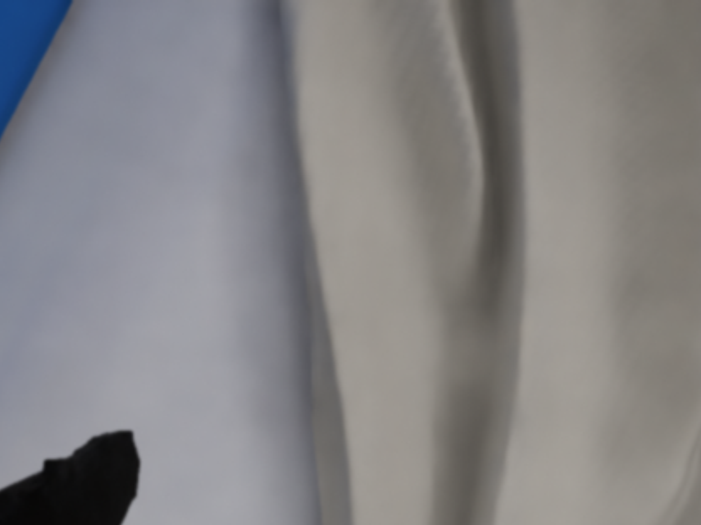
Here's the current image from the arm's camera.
| pixel (440, 253) depth along approach from the gripper tips | 9.1 cm |
| L/R of pixel (440, 253) w.r.t. gripper | left |
